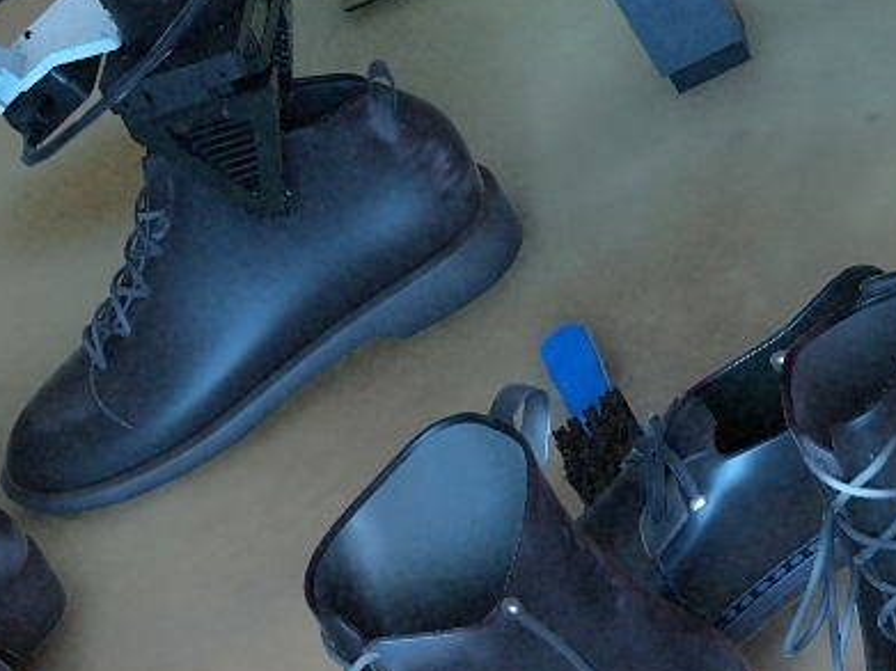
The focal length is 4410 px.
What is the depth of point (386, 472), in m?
1.581
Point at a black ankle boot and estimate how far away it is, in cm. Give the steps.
Pixel: (129, 424)
Endpoints: (37, 390), (460, 135)
Apparent span = sqrt((460 - 37)^2 + (390 - 135)^2) = 494 px
True span ≈ 23.8 cm
Depth = focal length * true span / apparent span = 4410 * 23.8 / 494 = 212.5 cm
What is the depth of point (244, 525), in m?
1.952
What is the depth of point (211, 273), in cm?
198.4
